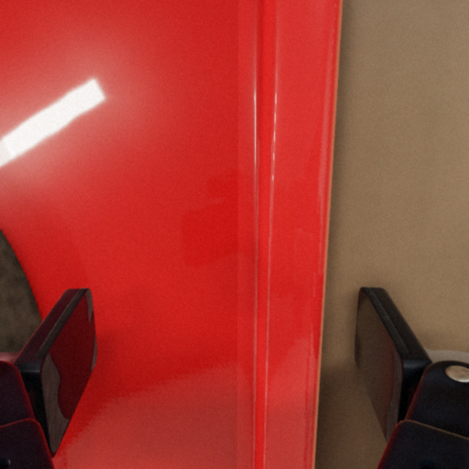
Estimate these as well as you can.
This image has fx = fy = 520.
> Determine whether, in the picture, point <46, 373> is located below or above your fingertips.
below
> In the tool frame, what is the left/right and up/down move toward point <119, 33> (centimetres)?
3.0 left, then 7.3 up
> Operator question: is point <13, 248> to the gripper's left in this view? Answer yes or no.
yes
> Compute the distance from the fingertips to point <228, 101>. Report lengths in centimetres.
5.8
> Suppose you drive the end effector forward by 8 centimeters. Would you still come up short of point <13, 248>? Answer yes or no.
no
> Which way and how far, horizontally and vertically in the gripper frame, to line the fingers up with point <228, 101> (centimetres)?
0.1 right, then 5.5 up
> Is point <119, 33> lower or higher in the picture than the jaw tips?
higher
